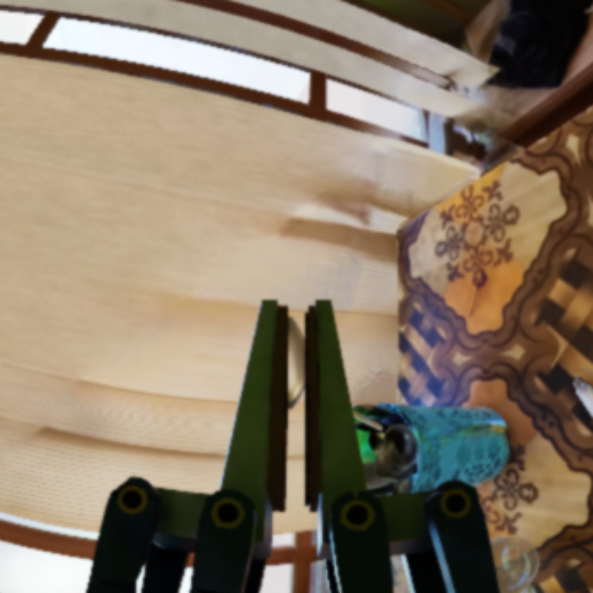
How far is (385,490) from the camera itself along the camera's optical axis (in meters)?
0.347

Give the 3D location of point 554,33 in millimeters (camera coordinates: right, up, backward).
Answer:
(567, 537, -586)

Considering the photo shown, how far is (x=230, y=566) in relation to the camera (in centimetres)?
5.8

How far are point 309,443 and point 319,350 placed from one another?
0.081ft

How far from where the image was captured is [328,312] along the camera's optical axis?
0.108 meters

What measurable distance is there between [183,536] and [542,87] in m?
0.959

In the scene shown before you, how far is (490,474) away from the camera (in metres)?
0.351

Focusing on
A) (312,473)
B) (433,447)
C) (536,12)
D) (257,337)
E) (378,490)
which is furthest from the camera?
(536,12)

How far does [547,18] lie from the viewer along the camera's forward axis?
59.0 centimetres

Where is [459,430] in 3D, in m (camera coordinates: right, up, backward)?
(0.150, -0.131, -0.340)

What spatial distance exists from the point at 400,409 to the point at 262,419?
287 millimetres

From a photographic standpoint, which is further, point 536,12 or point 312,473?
point 536,12

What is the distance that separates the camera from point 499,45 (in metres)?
0.746

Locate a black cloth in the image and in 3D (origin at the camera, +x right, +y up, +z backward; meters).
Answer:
(531, 18), at (0.553, 0.611, -0.630)

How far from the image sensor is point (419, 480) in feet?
0.980

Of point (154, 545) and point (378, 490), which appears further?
point (378, 490)

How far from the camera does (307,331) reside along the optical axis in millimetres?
108

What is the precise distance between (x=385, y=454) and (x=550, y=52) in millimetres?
848
